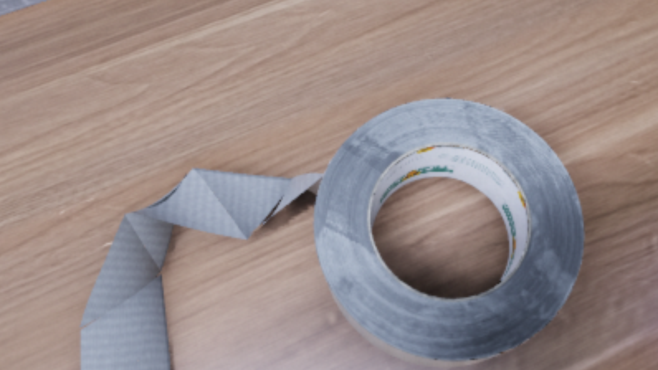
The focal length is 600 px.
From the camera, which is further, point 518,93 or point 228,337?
point 518,93

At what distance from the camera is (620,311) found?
318 millimetres

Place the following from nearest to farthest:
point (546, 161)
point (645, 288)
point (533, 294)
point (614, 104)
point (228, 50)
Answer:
point (533, 294) < point (546, 161) < point (645, 288) < point (614, 104) < point (228, 50)

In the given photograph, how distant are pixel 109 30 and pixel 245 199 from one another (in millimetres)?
159

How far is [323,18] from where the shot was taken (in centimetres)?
39.5

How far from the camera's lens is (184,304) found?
0.339m

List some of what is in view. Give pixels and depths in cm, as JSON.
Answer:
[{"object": "grey duct tape", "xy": [377, 162], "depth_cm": 30.5}]

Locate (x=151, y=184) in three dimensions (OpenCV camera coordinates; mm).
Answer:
(-102, -1, 364)

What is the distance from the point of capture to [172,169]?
366 mm

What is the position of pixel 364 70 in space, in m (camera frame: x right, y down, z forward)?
(0.023, -0.074, 0.380)

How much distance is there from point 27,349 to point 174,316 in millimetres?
75

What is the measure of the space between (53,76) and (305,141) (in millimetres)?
165

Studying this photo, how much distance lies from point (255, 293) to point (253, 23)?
0.578 ft

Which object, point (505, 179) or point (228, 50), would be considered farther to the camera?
point (228, 50)

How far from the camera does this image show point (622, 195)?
1.112 feet

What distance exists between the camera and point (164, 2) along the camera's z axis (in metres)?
0.408

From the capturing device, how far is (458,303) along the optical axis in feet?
0.915

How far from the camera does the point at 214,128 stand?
374 millimetres
